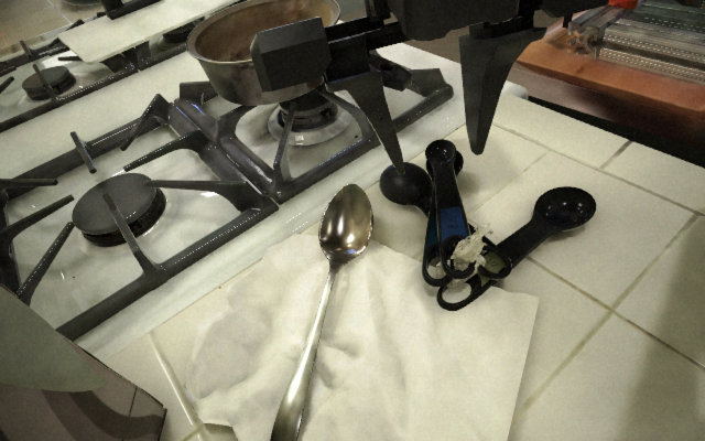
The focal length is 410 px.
The 3D distance between the measuring spoons located at (572,208) and the burner grate located at (272,181) comes to 24.4 centimetres.
The camera sees the metal spoon located at (335,232) at a depth of 30.5 centimetres.
The distance of point (19,149) from point (202,204) is about 27.6 centimetres.
From the viewpoint of this photo, the burner grate located at (272,181) is 37.0 centimetres away.
Judging by eye, point (574,161) is 33.5 centimetres from the camera.
The distance from the camera to the measuring spoons located at (572,208) comes out to 29.5 centimetres.
The estimated distance from the metal spoon located at (335,232) to point (574,161) is 20.5 centimetres.
